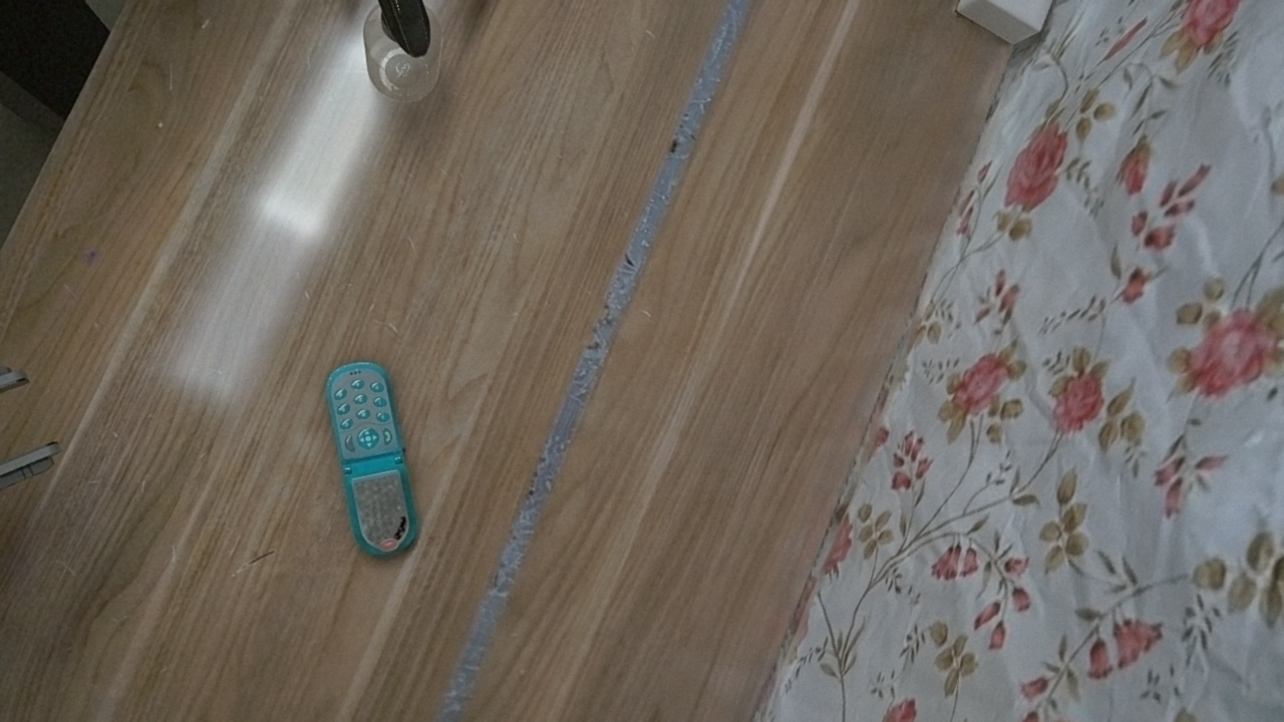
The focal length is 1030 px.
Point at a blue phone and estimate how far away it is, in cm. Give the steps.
Pixel: (376, 464)
Opposite edges: (355, 363), (391, 553)
Size in pixels = sqrt((391 - 355)^2 + (553 - 363)^2) = 193 px
Actual size: about 16.0 cm
Distance = focal length * actual size / size in pixels = 1030 * 16.0 / 193 = 85.4 cm
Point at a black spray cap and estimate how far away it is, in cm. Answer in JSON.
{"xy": [400, 14], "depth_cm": 71.0}
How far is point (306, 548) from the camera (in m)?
0.86
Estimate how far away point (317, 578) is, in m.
0.86
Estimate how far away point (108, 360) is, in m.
0.83
